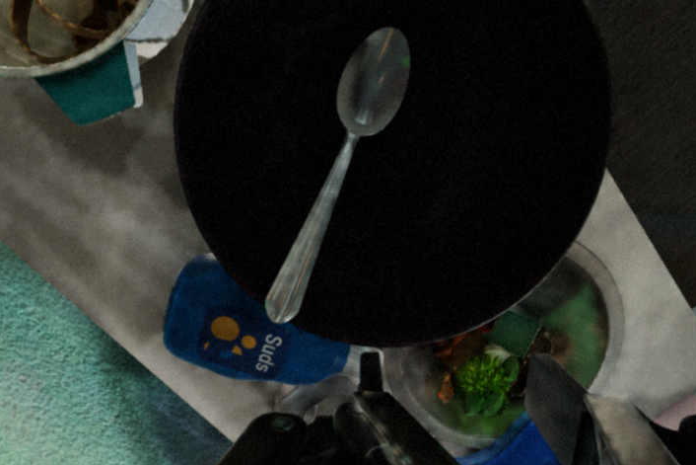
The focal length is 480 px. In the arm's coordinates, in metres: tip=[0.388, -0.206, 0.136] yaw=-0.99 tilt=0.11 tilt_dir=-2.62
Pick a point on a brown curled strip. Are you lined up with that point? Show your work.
Brown curled strip: at (53, 17)
Going straight down, the gripper lands at: (423, 289)
Error right in the picture ≈ -0.145 m
Error up in the picture ≈ 0.118 m
Picture right, in the arm's axes = (cos(yaw), sin(yaw)) = (cos(-0.99), sin(-0.99)) = (0.549, -0.836)
Picture up, in the arm's axes = (-sin(yaw), cos(yaw)) = (0.836, 0.549)
Move = error right × picture right + error up × picture up = -0.145 × (0.549, -0.836) + 0.118 × (0.836, 0.549) = (0.019, 0.186) m
Target = tip + move = (0.388, -0.206) + (0.019, 0.186) = (0.407, -0.020) m
Length of the move = √(0.019² + 0.186²) = 0.187 m
Lined up (within 0.02 m)? 0.187 ≥ 0.02, so no
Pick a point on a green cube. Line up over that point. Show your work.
Green cube: at (514, 329)
Going straight down, the gripper lands at: (423, 289)
Error right in the picture ≈ 0.083 m
Error up in the picture ≈ -0.069 m
Picture right, in the arm's axes = (cos(yaw), sin(yaw)) = (cos(-0.99), sin(-0.99)) = (0.549, -0.836)
Picture up, in the arm's axes = (-sin(yaw), cos(yaw)) = (0.836, 0.549)
Move = error right × picture right + error up × picture up = 0.083 × (0.549, -0.836) + (-0.069) × (0.836, 0.549) = (-0.012, -0.107) m
Target = tip + move = (0.388, -0.206) + (-0.012, -0.107) = (0.376, -0.313) m
Length of the move = √((-0.012)² + (-0.107)²) = 0.108 m
Lined up before moving (within 0.02 m)? 0.108 ≥ 0.02, so no
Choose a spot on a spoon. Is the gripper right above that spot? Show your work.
Spoon: at (371, 102)
Going straight down, the gripper lands at: (423, 289)
Error right in the picture ≈ -0.029 m
Error up in the picture ≈ 0.089 m
Picture right, in the arm's axes = (cos(yaw), sin(yaw)) = (cos(-0.99), sin(-0.99)) = (0.549, -0.836)
Picture up, in the arm's axes = (-sin(yaw), cos(yaw)) = (0.836, 0.549)
Move = error right × picture right + error up × picture up = -0.029 × (0.549, -0.836) + 0.089 × (0.836, 0.549) = (0.058, 0.073) m
Target = tip + move = (0.388, -0.206) + (0.058, 0.073) = (0.446, -0.133) m
Length of the move = √(0.058² + 0.073²) = 0.093 m
Lined up (within 0.02 m)? 0.093 ≥ 0.02, so no
